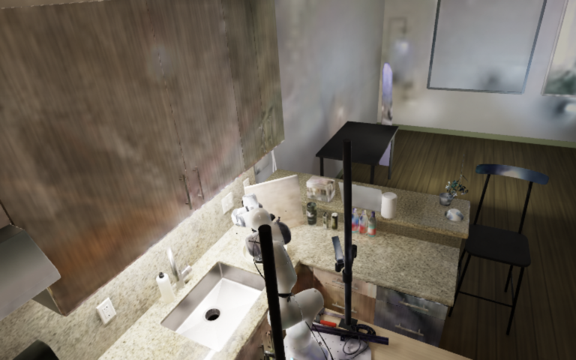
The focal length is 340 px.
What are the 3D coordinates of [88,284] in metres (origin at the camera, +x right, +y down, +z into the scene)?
(-0.700, 0.368, 1.213)

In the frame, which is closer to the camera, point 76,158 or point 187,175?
point 76,158

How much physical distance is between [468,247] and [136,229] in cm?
220.2

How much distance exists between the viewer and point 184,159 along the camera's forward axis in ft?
5.02

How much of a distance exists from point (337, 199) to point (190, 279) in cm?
114.5

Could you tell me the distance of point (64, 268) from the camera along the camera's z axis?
1123 millimetres

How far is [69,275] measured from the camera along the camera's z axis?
1.14 metres

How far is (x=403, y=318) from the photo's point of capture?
203.1cm

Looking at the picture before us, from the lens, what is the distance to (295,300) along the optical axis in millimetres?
1444

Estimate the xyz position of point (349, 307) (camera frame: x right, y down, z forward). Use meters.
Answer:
(0.311, 0.650, 1.753)

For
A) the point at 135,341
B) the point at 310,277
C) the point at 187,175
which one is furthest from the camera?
the point at 310,277

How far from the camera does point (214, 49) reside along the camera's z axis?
158.0cm

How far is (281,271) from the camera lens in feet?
4.73

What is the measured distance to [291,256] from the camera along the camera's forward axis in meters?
2.20

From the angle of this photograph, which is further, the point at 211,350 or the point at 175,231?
the point at 175,231

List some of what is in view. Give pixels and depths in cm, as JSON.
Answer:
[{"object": "cupboard door", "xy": [187, 83], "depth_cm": 146.7}, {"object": "cupboard drawer", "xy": [409, 301], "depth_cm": 194.8}, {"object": "cabinet drawer", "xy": [328, 276], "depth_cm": 215.6}, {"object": "white cylinder", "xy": [391, 208], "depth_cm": 223.0}, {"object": "stool", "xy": [478, 244], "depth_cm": 248.5}]

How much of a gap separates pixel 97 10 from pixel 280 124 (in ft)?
4.32

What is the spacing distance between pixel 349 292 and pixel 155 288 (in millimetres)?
1065
